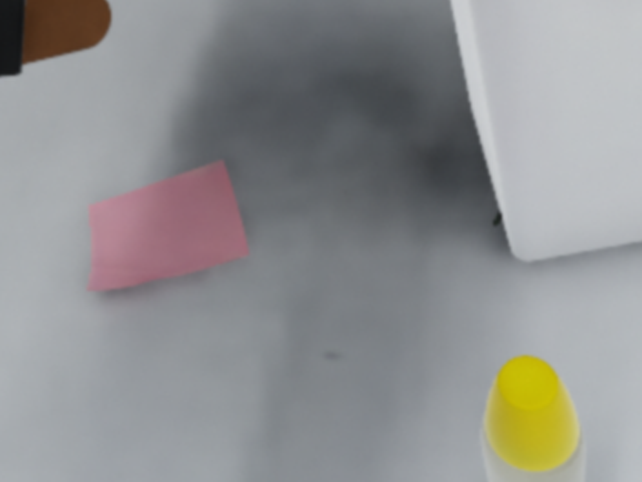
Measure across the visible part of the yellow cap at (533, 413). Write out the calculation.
Actual size ≈ 1.9 cm
Endpoints: (486, 413), (574, 413)
Size in the image = 574 - 486 = 88 px
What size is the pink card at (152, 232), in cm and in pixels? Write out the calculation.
Actual size ≈ 6.5 cm
Endpoints: (91, 251), (237, 207)
Size in the image = √((237 - 91)² + (251 - 207)²) = 152 px
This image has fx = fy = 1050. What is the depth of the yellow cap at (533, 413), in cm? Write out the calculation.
Distance from the camera = focal length × actual size / size in the image = 1050 × 1.9 / 88 = 22.7 cm
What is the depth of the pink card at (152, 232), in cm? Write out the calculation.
Distance from the camera = focal length × actual size / size in the image = 1050 × 6.5 / 152 = 44.9 cm
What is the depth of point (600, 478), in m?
0.34
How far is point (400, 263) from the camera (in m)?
0.40
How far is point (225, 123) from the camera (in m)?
0.47
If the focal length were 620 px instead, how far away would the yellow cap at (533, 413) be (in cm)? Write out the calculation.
Distance from the camera = focal length × actual size / size in the image = 620 × 1.9 / 88 = 13.4 cm
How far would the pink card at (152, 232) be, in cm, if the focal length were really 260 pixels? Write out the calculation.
Distance from the camera = focal length × actual size / size in the image = 260 × 6.5 / 152 = 11.1 cm
